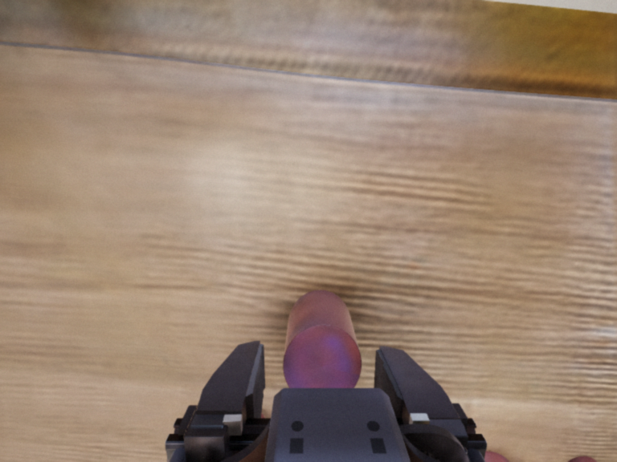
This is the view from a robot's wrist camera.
By my estimate, the tall red cylinder at <314, 331> is 14 centimetres from the camera.
In camera coordinates, the surface at <28, 183> has a depth of 17 centimetres.
The distance from the tall red cylinder at <314, 331> to the surface at <591, 354> is 17 centimetres.
Seen from the camera, the surface at <456, 18> lies at a depth of 15 centimetres.
